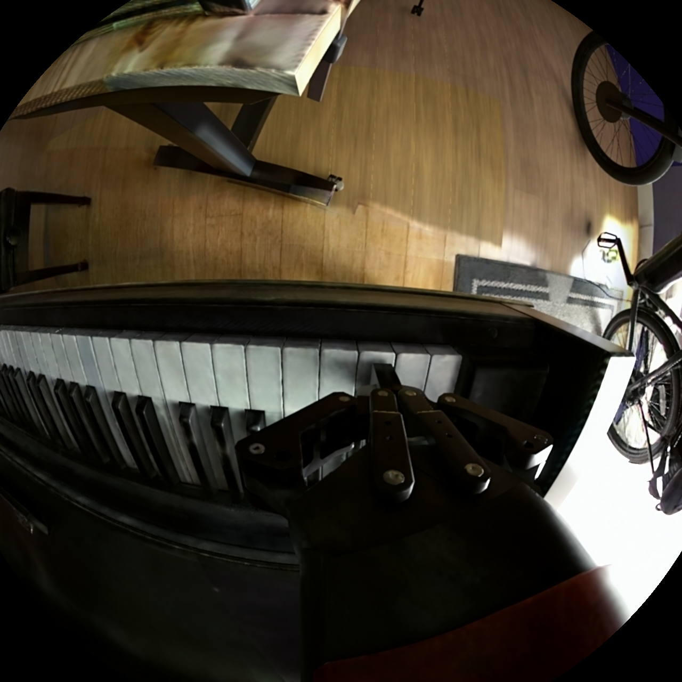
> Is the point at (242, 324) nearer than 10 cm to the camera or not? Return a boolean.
False
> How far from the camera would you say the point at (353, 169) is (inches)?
Around 31 in
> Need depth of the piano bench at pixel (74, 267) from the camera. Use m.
Around 0.73 m
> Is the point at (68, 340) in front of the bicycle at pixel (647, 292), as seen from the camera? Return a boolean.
True
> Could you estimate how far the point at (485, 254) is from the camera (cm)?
Around 87 cm
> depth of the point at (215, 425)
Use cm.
Around 17 cm
